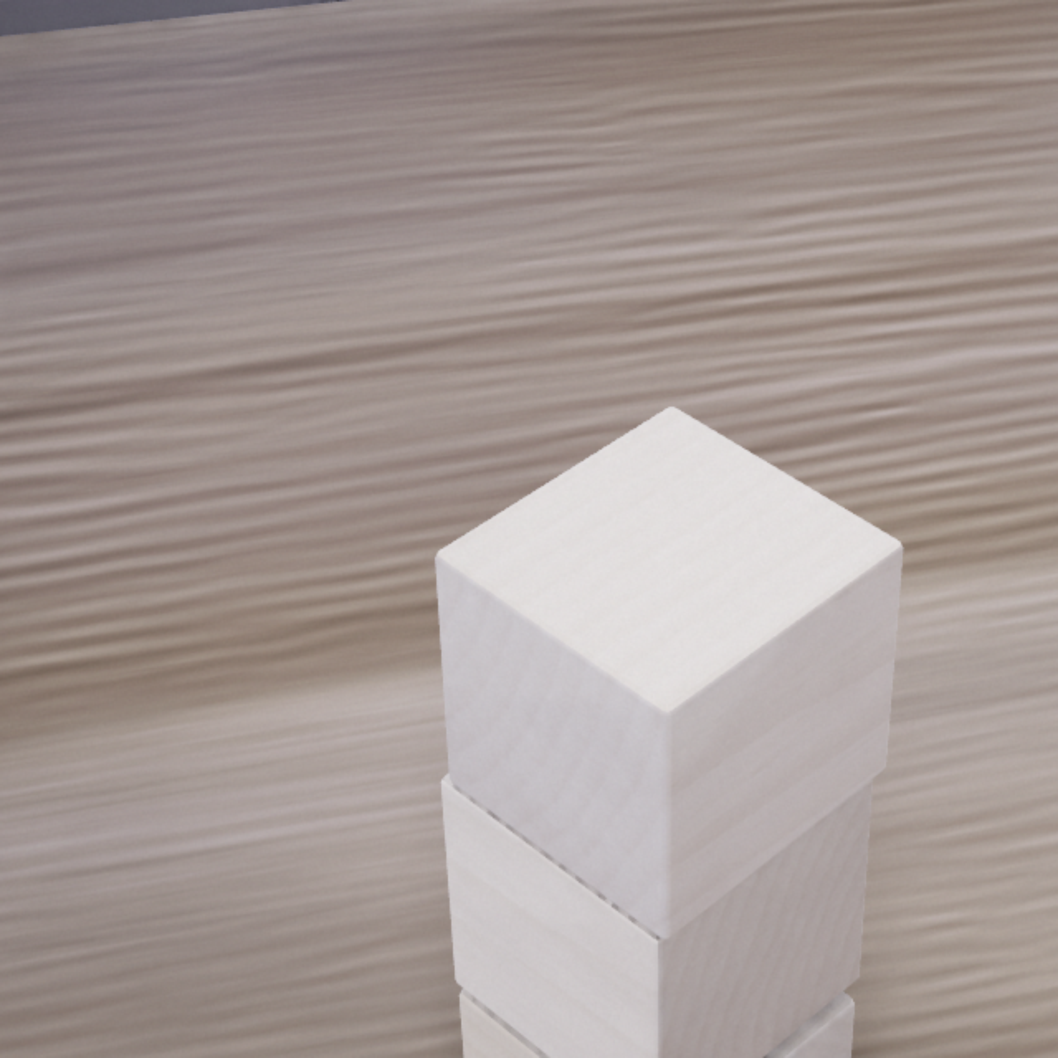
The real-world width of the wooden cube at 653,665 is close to 45mm.
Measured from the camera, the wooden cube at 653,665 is 240mm away.
